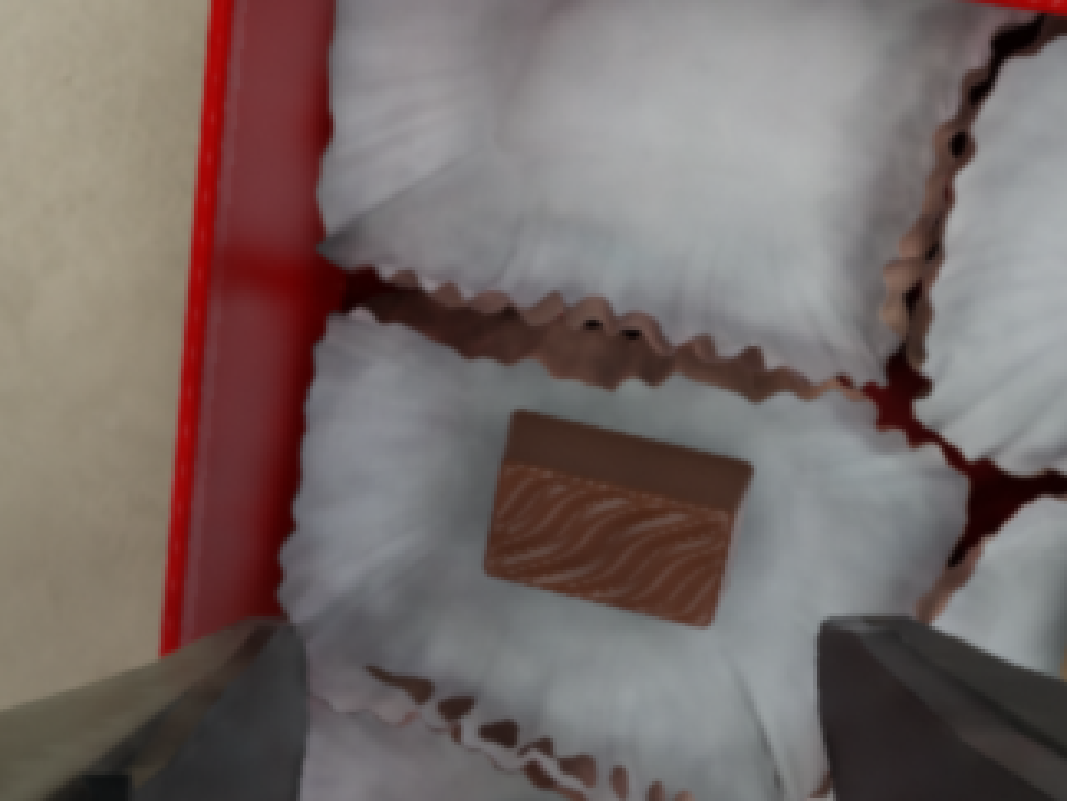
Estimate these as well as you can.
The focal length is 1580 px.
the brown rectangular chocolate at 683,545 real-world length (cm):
3.4
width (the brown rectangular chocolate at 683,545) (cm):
2.4
